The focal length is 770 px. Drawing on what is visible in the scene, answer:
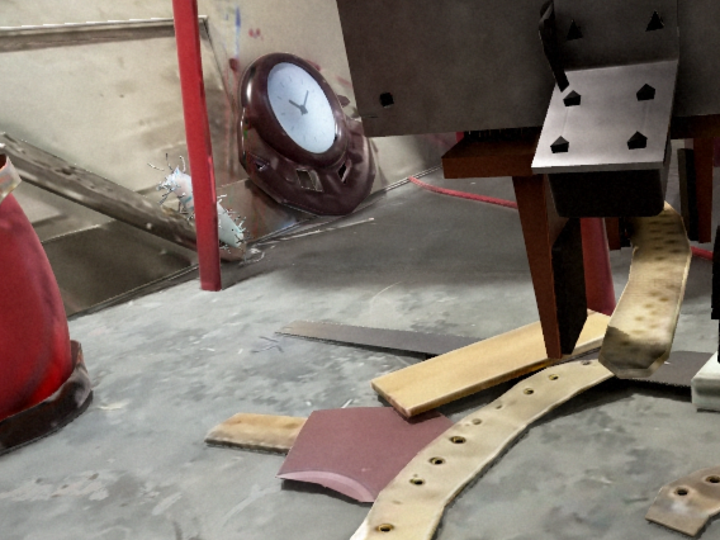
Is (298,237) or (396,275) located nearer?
(396,275)

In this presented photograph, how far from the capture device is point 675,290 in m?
0.253

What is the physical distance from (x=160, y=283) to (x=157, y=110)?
247mm

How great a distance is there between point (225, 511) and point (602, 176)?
0.383m

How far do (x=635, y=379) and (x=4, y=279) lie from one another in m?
0.482

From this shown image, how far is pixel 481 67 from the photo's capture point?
0.643 ft

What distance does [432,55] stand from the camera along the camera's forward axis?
0.200 m

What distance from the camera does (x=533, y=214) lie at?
0.216 m

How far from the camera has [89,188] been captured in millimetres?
918

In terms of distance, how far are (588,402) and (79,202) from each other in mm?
645

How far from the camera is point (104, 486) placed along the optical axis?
1.746 feet

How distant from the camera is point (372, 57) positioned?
0.208 m

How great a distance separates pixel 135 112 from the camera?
1.062m

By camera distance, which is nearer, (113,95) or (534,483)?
(534,483)

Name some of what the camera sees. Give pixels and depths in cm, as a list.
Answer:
- clock (279,107): 122.5 cm
- short tan strip (274,432): 55.9 cm

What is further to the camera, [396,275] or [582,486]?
[396,275]

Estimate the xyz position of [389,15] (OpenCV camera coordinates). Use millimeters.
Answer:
(8, -66, 201)

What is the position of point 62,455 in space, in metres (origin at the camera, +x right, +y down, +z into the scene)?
(-0.225, 0.141, 0.587)
